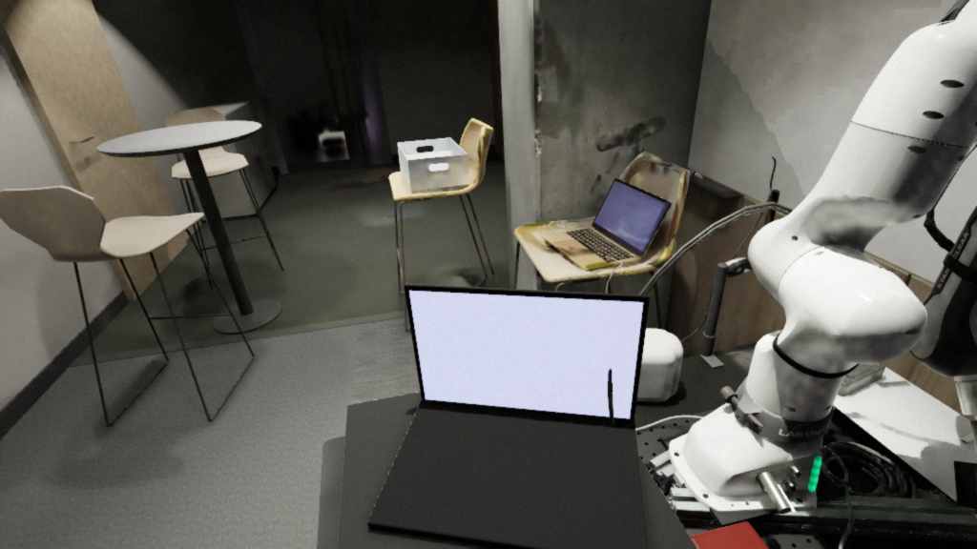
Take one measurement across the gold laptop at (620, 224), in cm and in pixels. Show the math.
True size: about 35.0 cm
Edges: (573, 261), (657, 196)
Size in pixels = sqrt((657 - 573)^2 + (261 - 196)^2) = 106 px
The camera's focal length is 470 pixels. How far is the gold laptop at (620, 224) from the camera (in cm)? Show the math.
Distance = focal length * true size / size in pixels = 470 * 35.0 / 106 = 155.2 cm
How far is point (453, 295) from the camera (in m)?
0.704
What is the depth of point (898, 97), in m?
0.485
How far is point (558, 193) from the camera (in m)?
1.856
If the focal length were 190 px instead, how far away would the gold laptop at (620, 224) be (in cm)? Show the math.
Distance = focal length * true size / size in pixels = 190 * 35.0 / 106 = 62.7 cm
